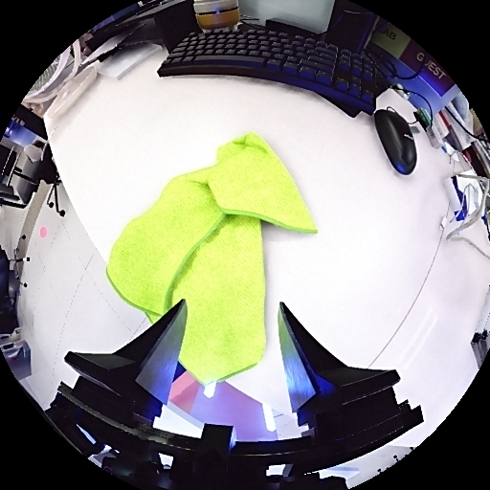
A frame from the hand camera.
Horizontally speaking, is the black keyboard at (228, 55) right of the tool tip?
no

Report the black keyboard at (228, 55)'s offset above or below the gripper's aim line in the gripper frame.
25.9 cm up

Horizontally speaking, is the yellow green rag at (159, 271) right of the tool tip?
no

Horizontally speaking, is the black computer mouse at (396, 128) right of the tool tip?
yes

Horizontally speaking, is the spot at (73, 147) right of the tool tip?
no

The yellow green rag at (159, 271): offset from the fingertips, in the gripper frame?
7.8 cm to the left / 1.2 cm down / 5.4 cm forward

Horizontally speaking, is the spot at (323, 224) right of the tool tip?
yes

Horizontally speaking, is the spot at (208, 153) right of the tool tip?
no

